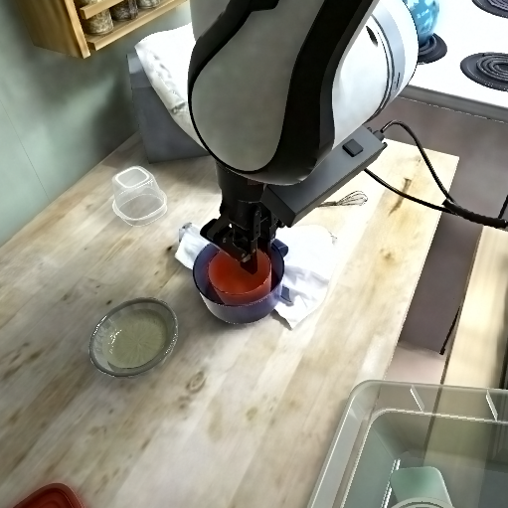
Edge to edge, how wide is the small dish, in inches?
3.8 in
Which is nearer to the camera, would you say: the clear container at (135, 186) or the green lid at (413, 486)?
The green lid
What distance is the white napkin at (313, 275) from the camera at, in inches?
23.6 in
